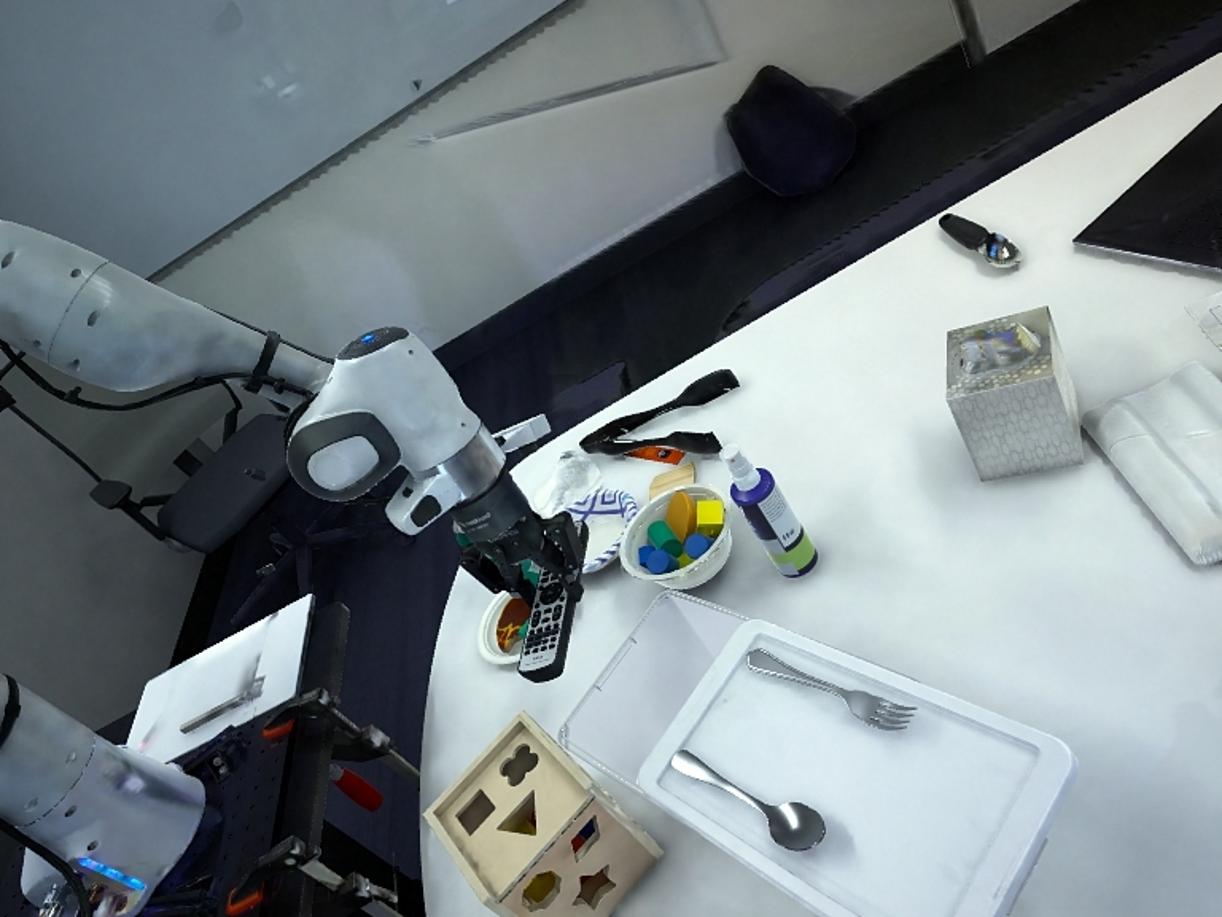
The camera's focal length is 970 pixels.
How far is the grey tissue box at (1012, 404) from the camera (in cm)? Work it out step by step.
Physical size ≈ 17.0 cm
Opposite edges: (991, 320), (1030, 472)
Apparent size = √((1030 − 991)² + (472 − 320)²) = 157 px
Distance from the camera = focal length × physical size / apparent size = 970 × 17.0 / 157 = 105.0 cm
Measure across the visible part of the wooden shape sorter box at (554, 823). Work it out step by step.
Physical size ≈ 14.1 cm
Opposite edges: (479, 899), (596, 782)
Apparent size = √((596 − 479)² + (899 − 782)²) = 165 px
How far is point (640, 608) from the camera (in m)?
1.22
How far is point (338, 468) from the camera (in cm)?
92.5
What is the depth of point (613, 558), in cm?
129.6
